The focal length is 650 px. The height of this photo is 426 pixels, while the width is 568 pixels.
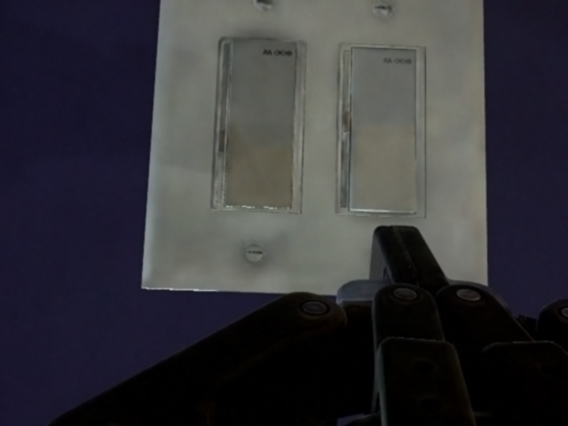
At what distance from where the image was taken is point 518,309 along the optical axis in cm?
24.6

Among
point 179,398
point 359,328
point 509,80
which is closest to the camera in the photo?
point 179,398

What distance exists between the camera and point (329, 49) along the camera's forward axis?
9.90 inches

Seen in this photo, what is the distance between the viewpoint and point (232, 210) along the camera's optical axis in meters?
0.241

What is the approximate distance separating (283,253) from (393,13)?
0.103 meters

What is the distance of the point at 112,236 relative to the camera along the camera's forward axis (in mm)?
240

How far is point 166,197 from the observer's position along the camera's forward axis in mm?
240

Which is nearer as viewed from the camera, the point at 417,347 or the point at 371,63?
the point at 417,347

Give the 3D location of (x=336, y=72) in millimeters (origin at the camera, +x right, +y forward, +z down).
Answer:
(20, 250, -54)

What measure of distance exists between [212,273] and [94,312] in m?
0.044

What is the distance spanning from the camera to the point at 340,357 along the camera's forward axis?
11.7 centimetres

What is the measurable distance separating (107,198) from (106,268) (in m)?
0.026

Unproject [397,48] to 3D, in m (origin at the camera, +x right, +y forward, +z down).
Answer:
(0.044, 0.252, -0.063)

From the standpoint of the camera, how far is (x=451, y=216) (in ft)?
0.797

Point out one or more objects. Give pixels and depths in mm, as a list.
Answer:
- rocker (265, 68): 246 mm

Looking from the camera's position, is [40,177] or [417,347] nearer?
[417,347]

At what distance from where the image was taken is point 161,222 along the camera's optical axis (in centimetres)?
23.9

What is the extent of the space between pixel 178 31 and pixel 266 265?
0.096 m
